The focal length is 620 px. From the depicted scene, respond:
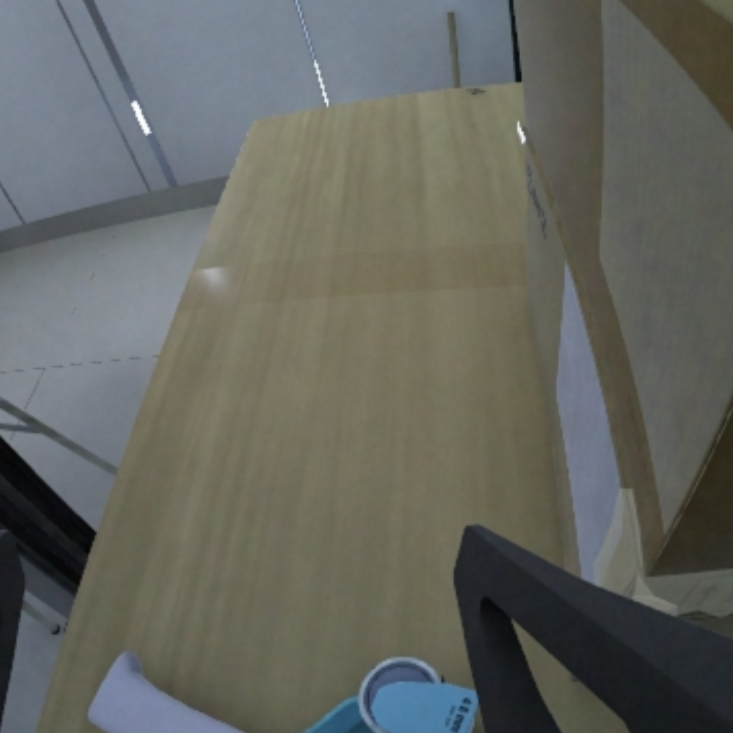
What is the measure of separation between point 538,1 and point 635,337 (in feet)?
0.555

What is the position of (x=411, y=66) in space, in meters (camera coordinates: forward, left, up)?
(1.731, -0.165, 0.909)

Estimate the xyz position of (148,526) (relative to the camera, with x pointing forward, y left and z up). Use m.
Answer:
(0.416, 0.157, -0.117)

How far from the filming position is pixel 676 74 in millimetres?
120

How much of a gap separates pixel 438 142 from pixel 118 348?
1.298 meters

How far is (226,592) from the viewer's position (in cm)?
37.3

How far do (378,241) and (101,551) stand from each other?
380mm

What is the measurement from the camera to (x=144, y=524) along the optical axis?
418 mm

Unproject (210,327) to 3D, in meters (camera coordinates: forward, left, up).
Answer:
(0.553, 0.143, 0.037)

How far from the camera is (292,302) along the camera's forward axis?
555 mm

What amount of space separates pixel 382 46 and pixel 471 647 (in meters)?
1.874

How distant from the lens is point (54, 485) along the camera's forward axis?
4.540 feet

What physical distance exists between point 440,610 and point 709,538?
0.215 meters

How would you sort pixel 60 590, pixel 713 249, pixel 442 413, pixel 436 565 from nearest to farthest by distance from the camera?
pixel 713 249 → pixel 436 565 → pixel 442 413 → pixel 60 590

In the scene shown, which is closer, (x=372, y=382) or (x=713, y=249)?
(x=713, y=249)

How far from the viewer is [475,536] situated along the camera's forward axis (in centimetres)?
11.0

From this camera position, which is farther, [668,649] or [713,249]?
[713,249]

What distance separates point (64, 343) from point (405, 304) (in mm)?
1578

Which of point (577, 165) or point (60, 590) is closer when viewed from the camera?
point (577, 165)

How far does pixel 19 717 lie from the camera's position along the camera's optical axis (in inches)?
38.23

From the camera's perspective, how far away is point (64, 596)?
71.9 cm

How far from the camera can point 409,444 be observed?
43.0cm

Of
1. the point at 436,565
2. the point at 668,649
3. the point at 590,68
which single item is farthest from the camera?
the point at 436,565
